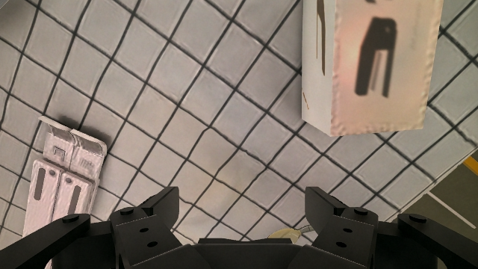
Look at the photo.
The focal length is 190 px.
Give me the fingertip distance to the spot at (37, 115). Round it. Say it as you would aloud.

twenty-four centimetres

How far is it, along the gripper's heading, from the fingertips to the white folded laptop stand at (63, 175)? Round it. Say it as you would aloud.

eight centimetres

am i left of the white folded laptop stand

no

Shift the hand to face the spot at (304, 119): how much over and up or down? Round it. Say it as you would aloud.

right six centimetres and up six centimetres

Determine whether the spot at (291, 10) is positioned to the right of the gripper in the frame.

yes

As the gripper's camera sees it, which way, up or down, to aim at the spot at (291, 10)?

up

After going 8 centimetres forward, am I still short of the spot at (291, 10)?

no

